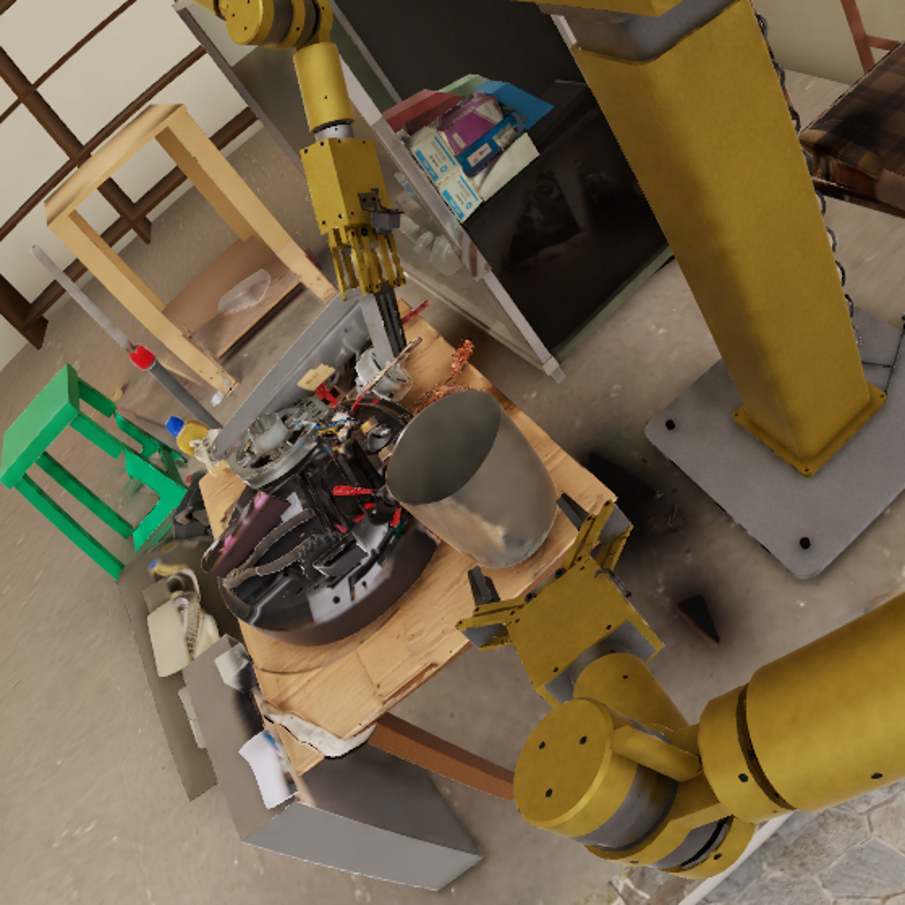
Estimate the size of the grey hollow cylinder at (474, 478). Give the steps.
Physical size ≈ 18.0 cm
Edge pixels: (413, 417), (540, 544)
Size in the image = √((540 - 413)² + (544 - 417)²) = 180 px
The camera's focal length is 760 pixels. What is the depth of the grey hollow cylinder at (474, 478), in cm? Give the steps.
Distance from the camera = focal length × physical size / size in the image = 760 × 18.0 / 180 = 76.0 cm
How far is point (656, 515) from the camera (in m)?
1.26
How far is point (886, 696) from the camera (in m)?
0.22
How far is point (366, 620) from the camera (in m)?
0.79
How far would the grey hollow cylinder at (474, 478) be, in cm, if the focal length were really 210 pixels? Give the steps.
Distance from the camera = focal length × physical size / size in the image = 210 × 18.0 / 180 = 21.0 cm
